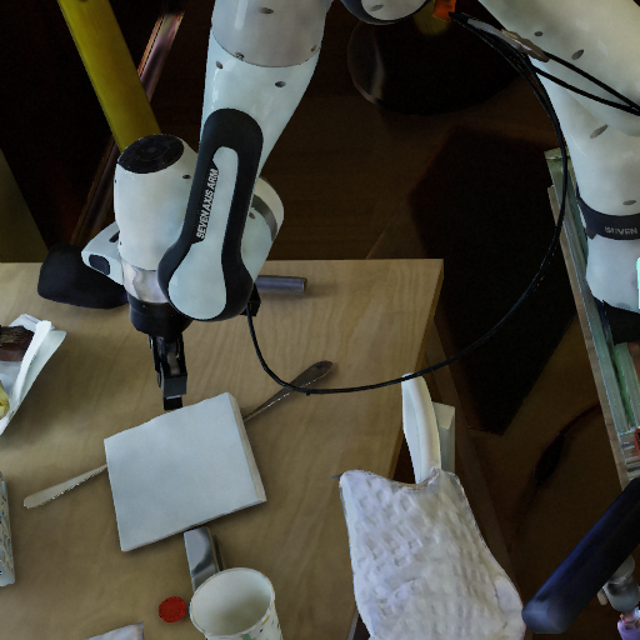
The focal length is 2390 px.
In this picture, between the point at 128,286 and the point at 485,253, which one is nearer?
the point at 128,286

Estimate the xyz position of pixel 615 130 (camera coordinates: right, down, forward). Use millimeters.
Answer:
(312, -200, 2530)

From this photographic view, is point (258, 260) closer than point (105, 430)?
Yes

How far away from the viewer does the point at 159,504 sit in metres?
2.697

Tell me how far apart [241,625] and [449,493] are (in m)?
0.282

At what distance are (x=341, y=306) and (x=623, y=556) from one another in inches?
37.93

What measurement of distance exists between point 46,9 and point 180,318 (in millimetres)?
1568

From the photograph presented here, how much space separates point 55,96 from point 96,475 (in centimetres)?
144.9

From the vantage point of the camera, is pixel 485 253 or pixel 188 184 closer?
pixel 188 184

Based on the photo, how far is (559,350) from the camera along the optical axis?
373.5cm

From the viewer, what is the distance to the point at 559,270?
3.847 metres

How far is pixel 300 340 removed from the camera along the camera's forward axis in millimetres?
2839

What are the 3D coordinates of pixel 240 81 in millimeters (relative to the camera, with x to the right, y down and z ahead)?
(-77, -231, 2327)

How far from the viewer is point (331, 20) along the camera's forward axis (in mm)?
4433

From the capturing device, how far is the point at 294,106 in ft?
7.759

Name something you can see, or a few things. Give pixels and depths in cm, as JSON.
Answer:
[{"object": "steel spoon", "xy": [46, 494], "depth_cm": 276.6}, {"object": "silver utensil", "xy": [313, 370], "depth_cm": 279.1}]

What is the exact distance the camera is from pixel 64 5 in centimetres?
310.8

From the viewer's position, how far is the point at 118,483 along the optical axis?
8.974 ft
